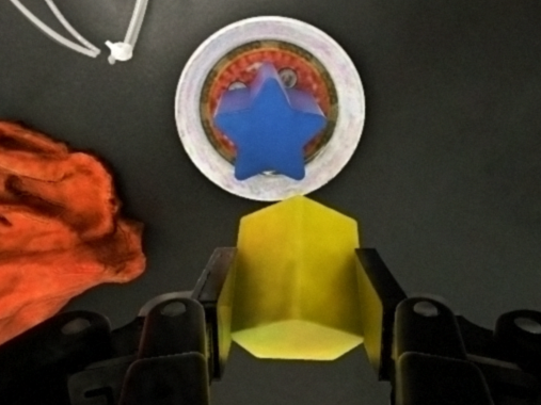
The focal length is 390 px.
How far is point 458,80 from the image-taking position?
184mm

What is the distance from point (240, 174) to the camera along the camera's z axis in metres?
0.156

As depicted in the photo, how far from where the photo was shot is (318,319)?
10.2 cm

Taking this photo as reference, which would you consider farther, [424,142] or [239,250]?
[424,142]

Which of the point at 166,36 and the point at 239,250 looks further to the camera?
the point at 166,36

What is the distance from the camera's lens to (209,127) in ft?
0.613

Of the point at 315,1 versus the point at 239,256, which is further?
the point at 315,1

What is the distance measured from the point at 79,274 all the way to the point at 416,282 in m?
0.193

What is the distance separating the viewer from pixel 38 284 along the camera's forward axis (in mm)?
186

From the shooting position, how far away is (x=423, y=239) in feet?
0.755

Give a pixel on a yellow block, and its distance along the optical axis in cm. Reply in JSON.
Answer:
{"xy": [283, 261], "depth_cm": 11.1}

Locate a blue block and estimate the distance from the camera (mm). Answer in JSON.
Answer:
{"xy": [267, 119], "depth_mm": 145}

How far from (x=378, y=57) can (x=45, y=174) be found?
6.47 inches

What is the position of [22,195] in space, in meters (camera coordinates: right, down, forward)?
(-0.122, -0.004, 0.197)

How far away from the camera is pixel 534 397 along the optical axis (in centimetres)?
7.1

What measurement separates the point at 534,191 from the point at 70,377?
23.9 centimetres

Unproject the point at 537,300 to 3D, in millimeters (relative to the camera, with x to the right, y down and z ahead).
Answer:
(181, 66, 258)

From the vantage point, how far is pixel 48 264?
17.9cm

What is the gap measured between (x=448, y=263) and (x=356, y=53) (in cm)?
14.4
